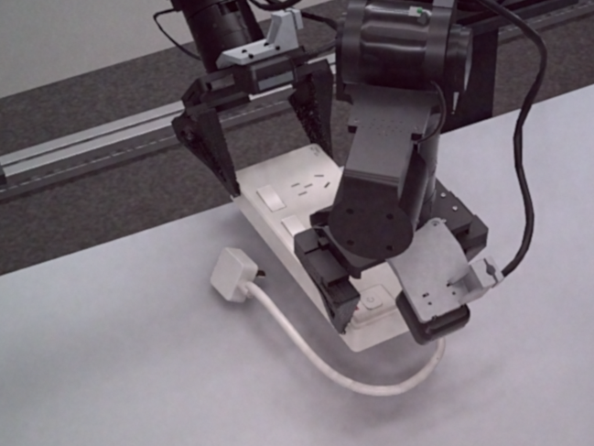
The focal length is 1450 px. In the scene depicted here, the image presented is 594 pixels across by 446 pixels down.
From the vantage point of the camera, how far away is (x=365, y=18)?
929 millimetres

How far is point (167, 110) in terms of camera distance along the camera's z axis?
7.565ft

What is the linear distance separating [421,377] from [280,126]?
50.81 inches

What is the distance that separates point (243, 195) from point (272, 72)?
0.116 meters

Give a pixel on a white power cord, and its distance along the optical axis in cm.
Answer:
[307, 349], 110.2 cm

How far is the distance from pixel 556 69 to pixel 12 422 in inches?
59.77

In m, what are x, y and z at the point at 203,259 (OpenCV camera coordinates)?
(-0.080, 0.031, 1.243)

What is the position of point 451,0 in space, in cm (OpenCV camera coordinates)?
(10.0, -14.4, 93.4)

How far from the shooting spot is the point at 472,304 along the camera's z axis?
1.193 m

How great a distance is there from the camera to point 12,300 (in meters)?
1.213

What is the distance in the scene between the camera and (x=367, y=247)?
0.947m

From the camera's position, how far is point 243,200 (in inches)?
47.80

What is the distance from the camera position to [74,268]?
1240mm

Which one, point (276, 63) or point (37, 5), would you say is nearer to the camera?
point (276, 63)

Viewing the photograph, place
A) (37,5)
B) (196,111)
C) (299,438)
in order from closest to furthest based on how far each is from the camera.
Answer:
1. (299,438)
2. (196,111)
3. (37,5)

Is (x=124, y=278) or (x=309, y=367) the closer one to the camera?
(x=309, y=367)

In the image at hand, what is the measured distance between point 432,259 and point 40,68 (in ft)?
5.201

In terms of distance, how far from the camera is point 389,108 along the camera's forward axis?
0.954 metres
